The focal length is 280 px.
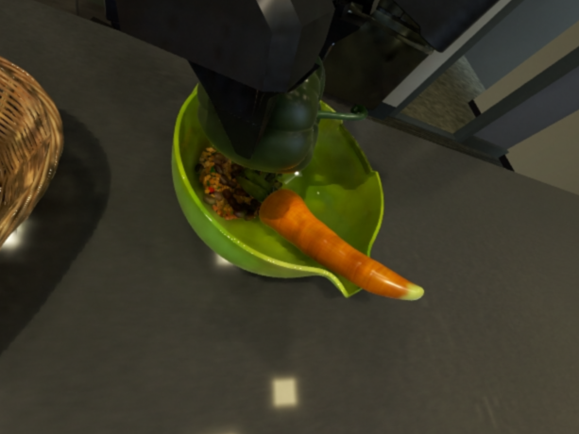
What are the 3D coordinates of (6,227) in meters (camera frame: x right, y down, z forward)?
(-0.151, 0.004, 0.146)

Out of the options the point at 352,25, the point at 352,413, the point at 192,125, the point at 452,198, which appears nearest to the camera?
the point at 352,25

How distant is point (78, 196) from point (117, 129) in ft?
0.254

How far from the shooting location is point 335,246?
20.3cm

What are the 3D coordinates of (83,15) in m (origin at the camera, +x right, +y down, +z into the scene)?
(-1.102, -1.084, 1.352)

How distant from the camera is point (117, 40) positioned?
0.980 feet

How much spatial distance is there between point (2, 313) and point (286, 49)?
0.235 meters

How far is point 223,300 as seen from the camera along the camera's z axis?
0.246 m

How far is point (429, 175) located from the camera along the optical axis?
0.493 meters

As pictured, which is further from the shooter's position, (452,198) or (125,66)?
(452,198)

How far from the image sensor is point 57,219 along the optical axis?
21.0 cm

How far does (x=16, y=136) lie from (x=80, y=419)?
198 millimetres

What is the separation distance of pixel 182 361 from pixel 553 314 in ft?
1.889

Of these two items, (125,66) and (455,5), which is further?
(125,66)

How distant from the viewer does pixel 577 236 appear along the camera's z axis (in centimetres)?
68.8

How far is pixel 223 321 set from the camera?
240mm

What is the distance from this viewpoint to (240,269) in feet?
0.867
